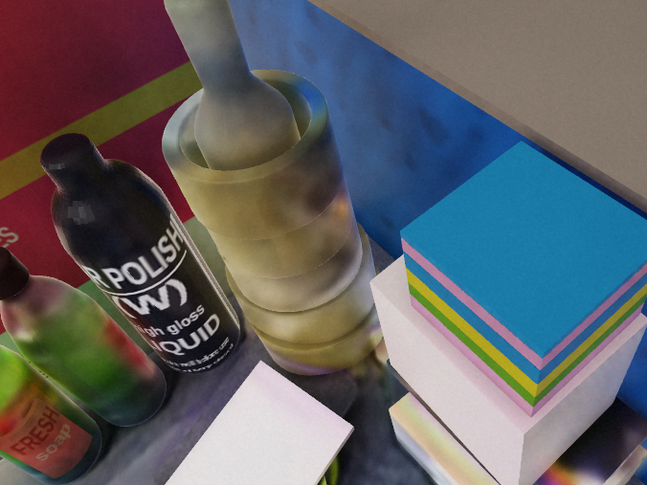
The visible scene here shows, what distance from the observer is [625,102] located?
0.985 feet

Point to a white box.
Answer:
(478, 416)

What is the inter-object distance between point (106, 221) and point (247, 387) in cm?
17.4

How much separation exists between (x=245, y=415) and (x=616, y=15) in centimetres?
37.0

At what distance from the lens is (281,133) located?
346 millimetres

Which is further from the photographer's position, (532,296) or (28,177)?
(28,177)

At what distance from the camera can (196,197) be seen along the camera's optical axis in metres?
0.35

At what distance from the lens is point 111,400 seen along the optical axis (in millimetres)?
488

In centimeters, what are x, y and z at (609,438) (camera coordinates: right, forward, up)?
(17.9, 37.6, -12.3)

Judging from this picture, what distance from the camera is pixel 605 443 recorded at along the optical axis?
0.38 metres

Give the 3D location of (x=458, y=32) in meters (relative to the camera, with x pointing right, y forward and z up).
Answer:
(0.080, 0.359, 0.124)

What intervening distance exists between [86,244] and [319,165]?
0.16 metres

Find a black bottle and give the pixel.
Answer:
(155,253)

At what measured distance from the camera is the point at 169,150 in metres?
0.35

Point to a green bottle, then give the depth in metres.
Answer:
(108, 366), 0.464 metres

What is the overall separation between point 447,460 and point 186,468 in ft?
0.63

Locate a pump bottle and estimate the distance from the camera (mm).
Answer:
(229,114), 334 mm

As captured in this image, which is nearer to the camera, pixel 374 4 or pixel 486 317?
pixel 486 317

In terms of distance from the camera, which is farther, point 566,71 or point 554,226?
point 566,71

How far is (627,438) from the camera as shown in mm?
374

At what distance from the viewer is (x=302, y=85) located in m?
0.36
